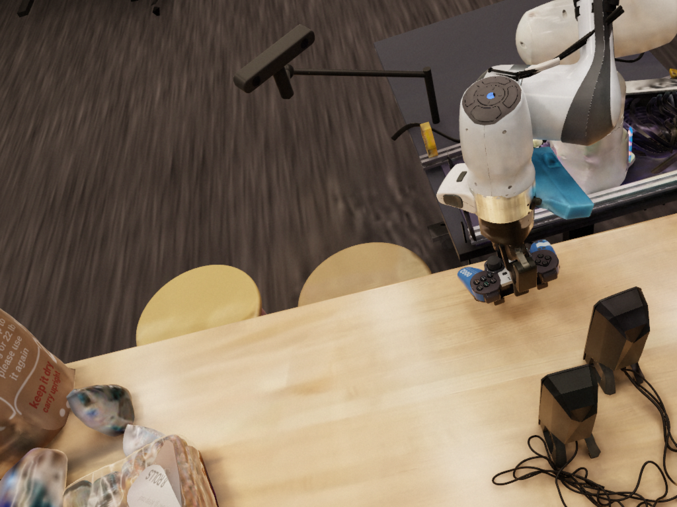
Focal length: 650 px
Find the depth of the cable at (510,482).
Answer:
It's roughly 85.1cm from the lens.
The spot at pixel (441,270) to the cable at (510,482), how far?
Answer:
It comes to 153.7cm.
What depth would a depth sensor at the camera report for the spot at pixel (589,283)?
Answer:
Maybe 104.5cm.
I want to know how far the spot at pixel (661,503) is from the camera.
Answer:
Its depth is about 81.3cm.
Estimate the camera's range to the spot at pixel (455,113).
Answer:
157.7cm, roughly.
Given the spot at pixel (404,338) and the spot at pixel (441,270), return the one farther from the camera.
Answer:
The spot at pixel (441,270) is further away.
